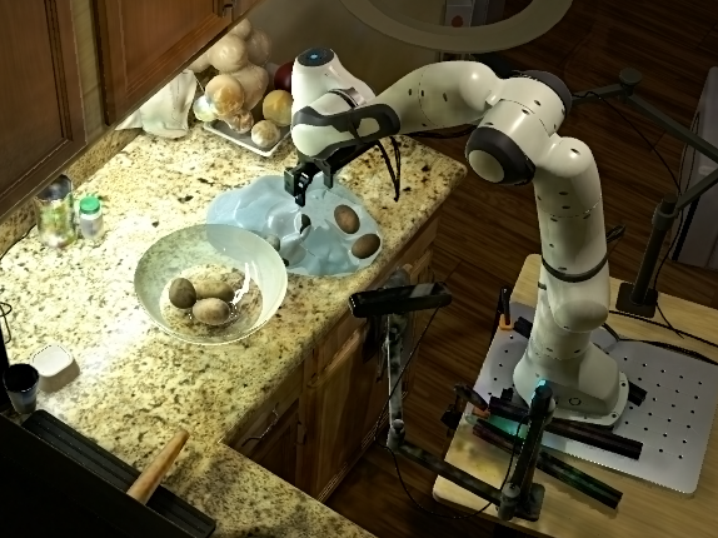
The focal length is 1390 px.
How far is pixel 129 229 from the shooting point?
2887 mm

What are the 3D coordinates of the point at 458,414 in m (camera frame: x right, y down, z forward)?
(0.195, 0.286, 2.735)

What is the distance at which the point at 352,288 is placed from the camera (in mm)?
2819

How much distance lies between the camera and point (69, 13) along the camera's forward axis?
2106 millimetres

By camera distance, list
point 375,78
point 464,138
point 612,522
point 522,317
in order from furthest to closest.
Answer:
point 464,138 → point 375,78 → point 522,317 → point 612,522

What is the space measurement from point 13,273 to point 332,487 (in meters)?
1.02

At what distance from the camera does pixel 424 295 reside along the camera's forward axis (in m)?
2.30

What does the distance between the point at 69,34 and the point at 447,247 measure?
2161mm

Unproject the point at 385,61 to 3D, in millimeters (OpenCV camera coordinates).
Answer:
(80, -619, 4165)

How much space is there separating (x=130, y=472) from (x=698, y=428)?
1089mm

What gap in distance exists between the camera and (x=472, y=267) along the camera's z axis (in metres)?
4.11

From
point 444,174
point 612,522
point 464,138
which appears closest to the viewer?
point 612,522

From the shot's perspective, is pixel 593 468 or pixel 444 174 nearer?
pixel 593 468

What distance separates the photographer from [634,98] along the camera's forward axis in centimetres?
291.2

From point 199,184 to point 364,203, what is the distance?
35.7cm

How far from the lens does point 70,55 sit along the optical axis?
216.0cm

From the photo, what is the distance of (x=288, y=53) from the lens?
3.57m

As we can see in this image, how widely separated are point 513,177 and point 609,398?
0.61 metres

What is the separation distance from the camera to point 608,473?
2.64 metres

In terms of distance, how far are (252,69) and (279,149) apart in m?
0.19

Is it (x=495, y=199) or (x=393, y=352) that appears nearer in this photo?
(x=393, y=352)

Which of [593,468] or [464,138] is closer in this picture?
[593,468]

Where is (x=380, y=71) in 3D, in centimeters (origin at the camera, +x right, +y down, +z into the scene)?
(6.6, -59.0, 416.7)
